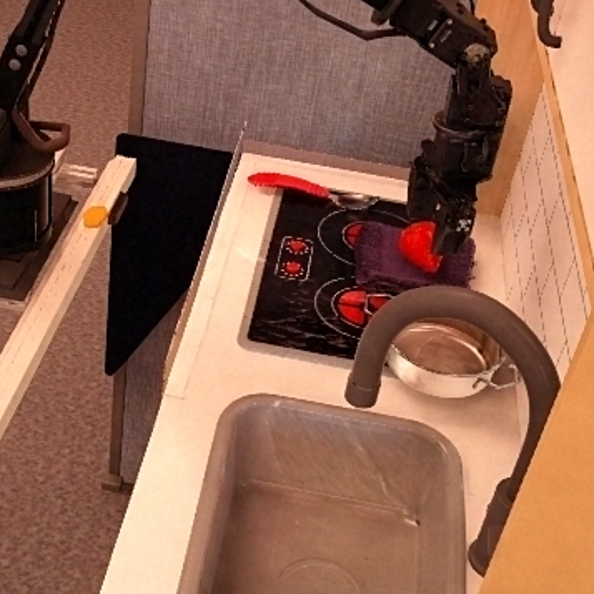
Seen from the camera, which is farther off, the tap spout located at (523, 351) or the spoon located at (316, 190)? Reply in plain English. The spoon.
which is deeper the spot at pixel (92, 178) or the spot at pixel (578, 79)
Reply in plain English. The more distant is the spot at pixel (92, 178).
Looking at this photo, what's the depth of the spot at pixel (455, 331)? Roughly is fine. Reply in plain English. Close to 89 centimetres.
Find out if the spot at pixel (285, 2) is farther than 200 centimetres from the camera nope
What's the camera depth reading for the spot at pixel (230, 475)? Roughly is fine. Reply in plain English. Estimated at 77 centimetres.
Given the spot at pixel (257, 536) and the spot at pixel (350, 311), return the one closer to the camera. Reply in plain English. Should be the spot at pixel (257, 536).
